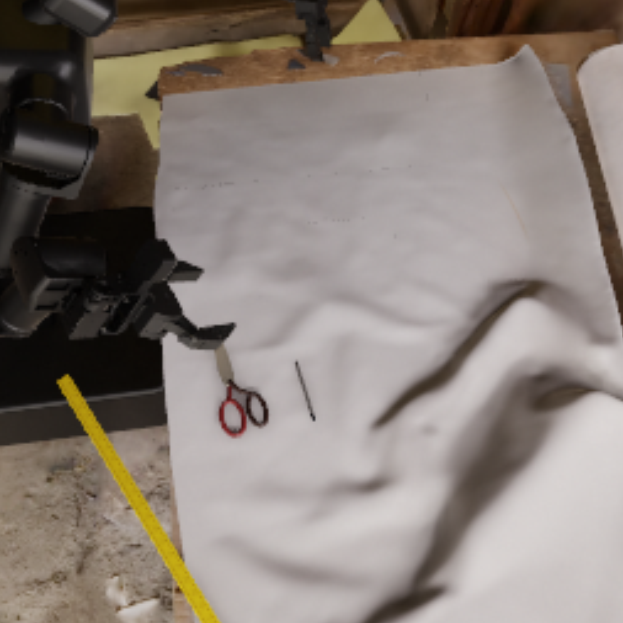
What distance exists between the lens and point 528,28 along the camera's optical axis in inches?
89.62

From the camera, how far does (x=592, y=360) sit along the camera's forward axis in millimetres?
1565

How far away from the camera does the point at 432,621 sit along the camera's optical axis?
1.35m

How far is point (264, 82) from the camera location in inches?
77.62

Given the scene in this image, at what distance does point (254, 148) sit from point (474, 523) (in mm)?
955

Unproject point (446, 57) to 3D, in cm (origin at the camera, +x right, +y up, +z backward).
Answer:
(34.9, 65.6, -205.4)

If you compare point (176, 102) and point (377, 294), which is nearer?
point (377, 294)

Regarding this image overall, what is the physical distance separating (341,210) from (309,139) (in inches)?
8.52

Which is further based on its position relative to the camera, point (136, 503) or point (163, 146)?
point (163, 146)

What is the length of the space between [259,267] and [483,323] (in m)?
0.47

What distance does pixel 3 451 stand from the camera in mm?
2226

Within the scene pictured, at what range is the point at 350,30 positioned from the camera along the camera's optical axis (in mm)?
3013

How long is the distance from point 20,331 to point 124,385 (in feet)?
2.37

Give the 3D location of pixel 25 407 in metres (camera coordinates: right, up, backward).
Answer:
(-0.686, -0.226, -1.965)

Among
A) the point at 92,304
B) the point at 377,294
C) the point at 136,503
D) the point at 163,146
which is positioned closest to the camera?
the point at 92,304

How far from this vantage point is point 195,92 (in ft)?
6.36

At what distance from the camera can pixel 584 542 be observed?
1.44 meters
